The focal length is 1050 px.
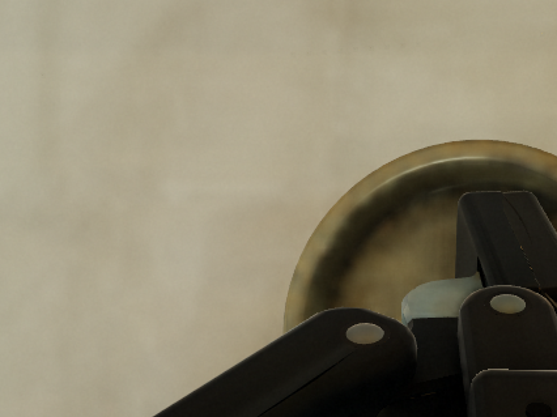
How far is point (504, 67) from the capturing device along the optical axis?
0.589 ft

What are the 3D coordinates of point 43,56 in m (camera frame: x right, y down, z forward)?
(-0.049, -0.032, 0.222)

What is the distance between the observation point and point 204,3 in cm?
21.0

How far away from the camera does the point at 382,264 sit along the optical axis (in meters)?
0.185

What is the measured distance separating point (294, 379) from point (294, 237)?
0.074 m

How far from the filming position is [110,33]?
0.217 m

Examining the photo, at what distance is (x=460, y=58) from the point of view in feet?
0.601

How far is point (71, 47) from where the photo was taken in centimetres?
22.0

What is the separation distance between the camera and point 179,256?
193mm

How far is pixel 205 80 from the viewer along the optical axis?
20.3cm

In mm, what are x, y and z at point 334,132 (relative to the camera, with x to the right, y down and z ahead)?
(10, -14, 189)

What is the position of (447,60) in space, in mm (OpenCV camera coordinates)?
(30, -26, 184)

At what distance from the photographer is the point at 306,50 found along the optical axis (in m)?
0.196
